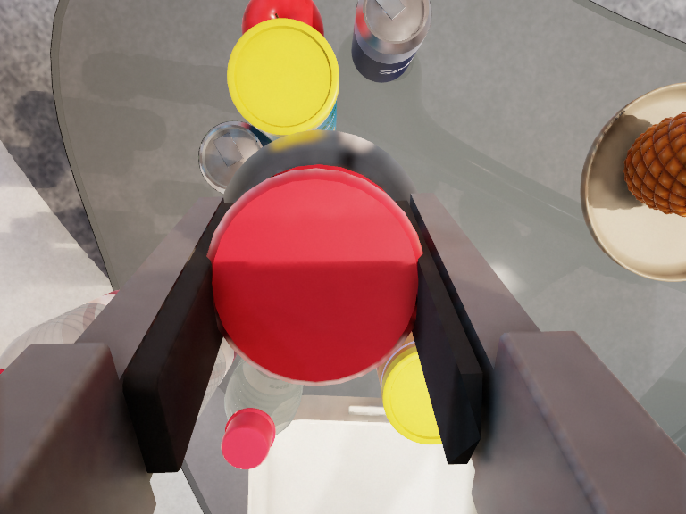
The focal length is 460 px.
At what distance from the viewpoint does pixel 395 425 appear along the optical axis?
0.311 meters

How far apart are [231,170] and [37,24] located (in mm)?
735

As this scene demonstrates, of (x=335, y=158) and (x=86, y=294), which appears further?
(x=86, y=294)

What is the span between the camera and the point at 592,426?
0.030m

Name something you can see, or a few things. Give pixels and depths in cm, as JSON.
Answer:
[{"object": "can", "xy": [395, 47], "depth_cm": 36.6}, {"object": "tea caddy", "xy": [287, 56], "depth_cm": 28.0}]

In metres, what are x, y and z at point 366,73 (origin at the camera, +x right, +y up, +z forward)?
(0.023, 0.177, 0.448)

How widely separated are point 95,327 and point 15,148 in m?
1.003

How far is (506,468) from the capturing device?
3.9cm

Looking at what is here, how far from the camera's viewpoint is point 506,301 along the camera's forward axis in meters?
0.051

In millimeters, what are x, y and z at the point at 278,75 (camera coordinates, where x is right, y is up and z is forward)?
(-39, 110, 282)

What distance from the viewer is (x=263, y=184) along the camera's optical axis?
60mm

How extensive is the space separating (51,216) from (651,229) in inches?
37.48

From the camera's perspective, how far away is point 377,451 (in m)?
0.523

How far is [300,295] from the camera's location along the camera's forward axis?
0.200ft

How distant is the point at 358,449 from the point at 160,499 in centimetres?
64.3

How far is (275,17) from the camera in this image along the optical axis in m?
0.401

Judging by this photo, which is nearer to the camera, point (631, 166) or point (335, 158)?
point (335, 158)

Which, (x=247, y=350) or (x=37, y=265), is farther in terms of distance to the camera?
(x=37, y=265)
